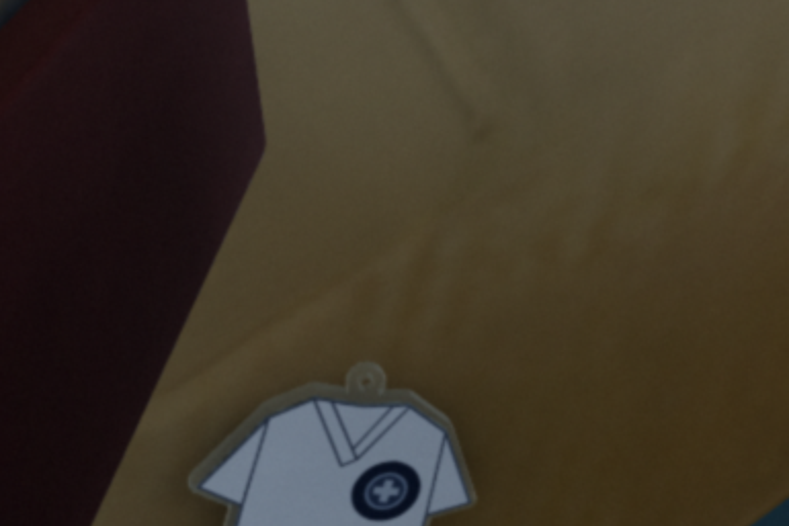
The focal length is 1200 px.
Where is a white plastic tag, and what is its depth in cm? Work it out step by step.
Pixel: (324, 516)
Edge pixels: (217, 503), (475, 503)
Apparent span = 475 − 217 = 258 px
Physical span ≈ 4.6 cm
Distance = focal length × physical span ÷ apparent span = 1200 × 4.6 ÷ 258 = 21.4 cm
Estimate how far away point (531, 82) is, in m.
0.20
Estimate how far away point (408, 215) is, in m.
0.20
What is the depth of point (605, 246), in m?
0.22
